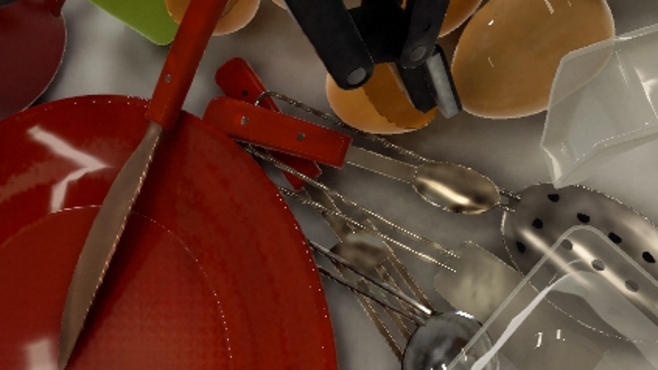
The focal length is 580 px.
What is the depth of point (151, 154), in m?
0.24
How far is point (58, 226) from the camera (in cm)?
27.0
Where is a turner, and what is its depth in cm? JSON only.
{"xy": [476, 269], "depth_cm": 20.9}
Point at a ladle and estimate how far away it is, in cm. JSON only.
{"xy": [419, 350], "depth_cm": 20.5}
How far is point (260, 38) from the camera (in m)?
0.28
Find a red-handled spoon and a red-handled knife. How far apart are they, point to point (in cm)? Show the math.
Red-handled spoon: at (283, 129), depth ≈ 23.6 cm
Red-handled knife: at (123, 196), depth ≈ 24.7 cm
Gap in the image plane ≈ 7.5 cm
Depth gap = 24.7 - 23.6 = 1.1 cm
Distance = √(gap in the image plane² + depth gap²) = √(7.5² + 1.1²) = 7.6 cm
